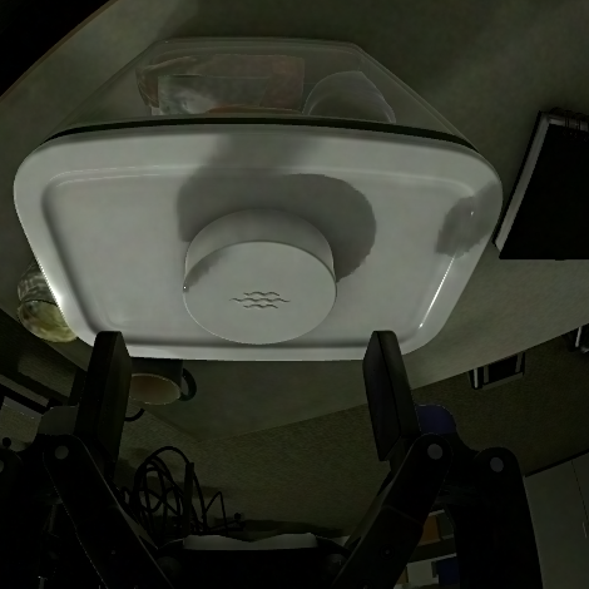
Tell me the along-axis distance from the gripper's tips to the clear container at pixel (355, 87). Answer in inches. roughly 2.3 inches
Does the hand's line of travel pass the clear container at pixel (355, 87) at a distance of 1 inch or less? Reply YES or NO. NO
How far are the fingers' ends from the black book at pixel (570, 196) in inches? roughly 12.3 inches
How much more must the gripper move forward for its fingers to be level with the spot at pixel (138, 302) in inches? roughly 0.6 inches
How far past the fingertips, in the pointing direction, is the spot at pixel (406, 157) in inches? roughly 0.4 inches
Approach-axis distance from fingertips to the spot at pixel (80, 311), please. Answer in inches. roughly 0.5 inches
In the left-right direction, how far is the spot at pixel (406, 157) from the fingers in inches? right 1.7 inches
